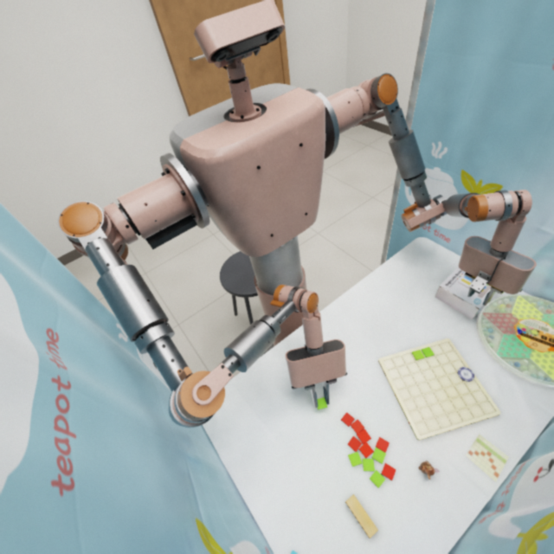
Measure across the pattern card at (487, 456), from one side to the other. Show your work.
True span: about 6.6 cm
Edges: (479, 468), (495, 446)
Span in pixels = sqrt((495 - 479)^2 + (468 - 446)^2) = 27 px
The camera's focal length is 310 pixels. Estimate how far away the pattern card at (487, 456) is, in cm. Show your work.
Depth = focal length * true span / span in pixels = 310 * 6.6 / 27 = 75.8 cm
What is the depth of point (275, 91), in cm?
69.5
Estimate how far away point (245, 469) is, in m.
0.76
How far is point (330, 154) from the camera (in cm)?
77.4
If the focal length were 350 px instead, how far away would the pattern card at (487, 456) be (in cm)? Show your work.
Depth = focal length * true span / span in pixels = 350 * 6.6 / 27 = 85.6 cm
